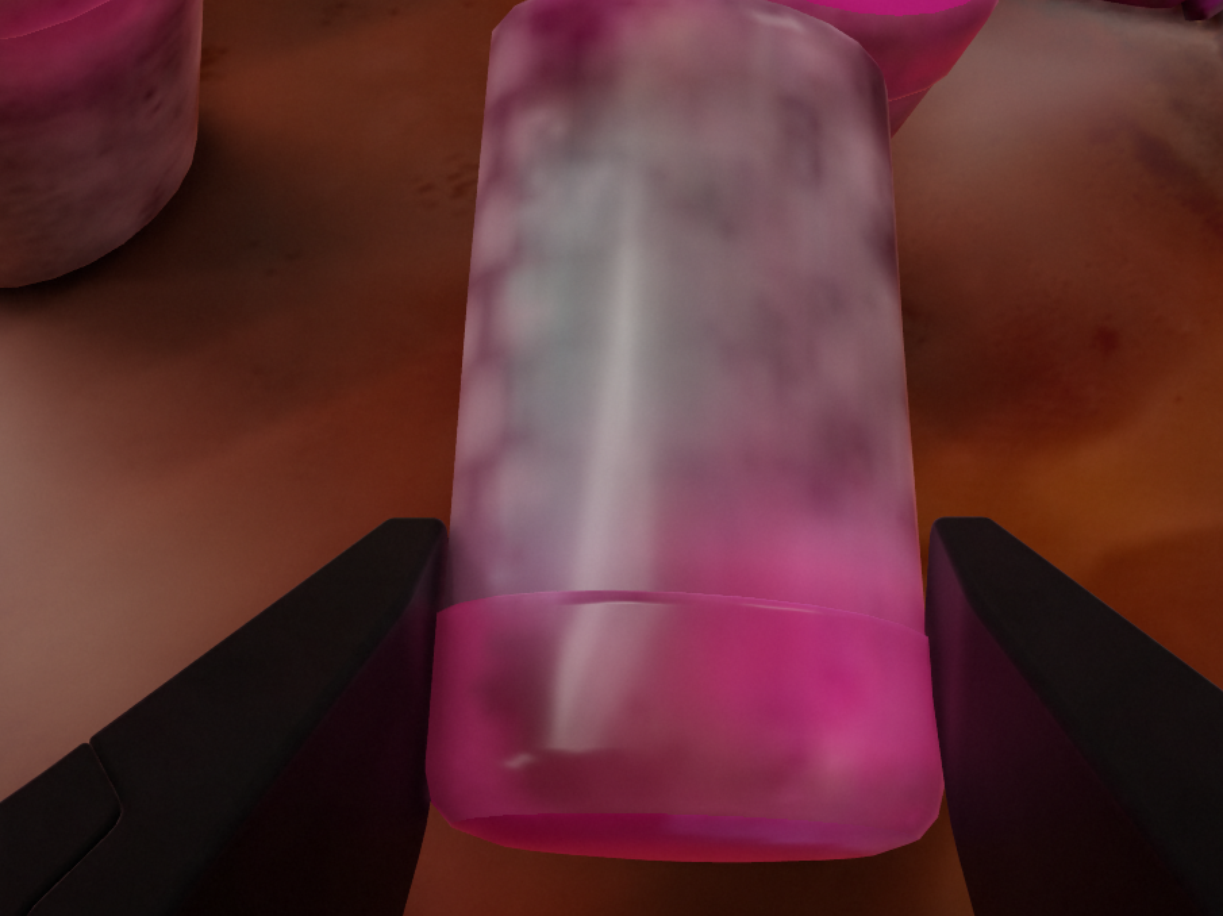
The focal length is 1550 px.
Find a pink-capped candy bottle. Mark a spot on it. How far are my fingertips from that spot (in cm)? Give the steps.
Where the fingertips would meet: pixel (675, 583), depth ≈ 11.3 cm
Pink-capped candy bottle: pixel (708, 299), depth ≈ 11.2 cm
Ahead = object depth - fingertip depth = 11.2 - 11.3 = -0.1 cm
Right of the fingertips ≈ 0.2 cm
Down from the fingertips ≈ -2.1 cm
Total distance = sqrt(ahead^2 + right^2 + down^2) = sqrt((-0.1)^2 + 0.2^2 + (-2.1)^2) = 2.1 cm
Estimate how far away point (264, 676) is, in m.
0.085
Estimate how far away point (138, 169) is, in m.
0.171
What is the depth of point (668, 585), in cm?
10.2
